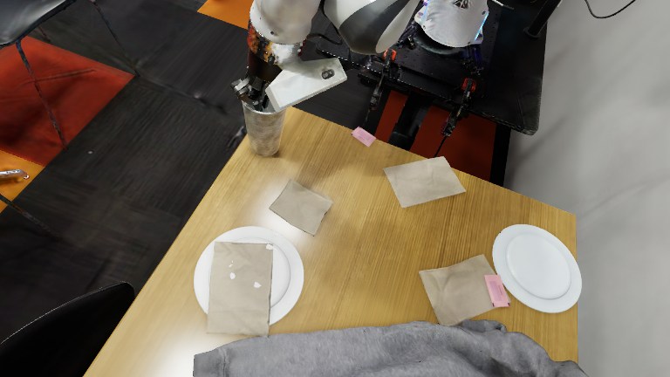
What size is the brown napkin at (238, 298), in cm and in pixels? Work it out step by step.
Physical size: about 15.6 cm
Endpoints: (237, 334), (242, 242)
Size in the image = sqrt((242 - 237)^2 + (334 - 242)^2) = 92 px
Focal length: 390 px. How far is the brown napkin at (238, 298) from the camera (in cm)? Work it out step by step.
Depth = focal length * physical size / size in the image = 390 * 15.6 / 92 = 66.1 cm
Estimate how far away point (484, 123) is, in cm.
213.9
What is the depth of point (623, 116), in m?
1.154
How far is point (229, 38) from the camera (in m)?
2.182
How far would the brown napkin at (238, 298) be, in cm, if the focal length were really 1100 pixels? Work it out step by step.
Depth = focal length * physical size / size in the image = 1100 * 15.6 / 92 = 186.5 cm
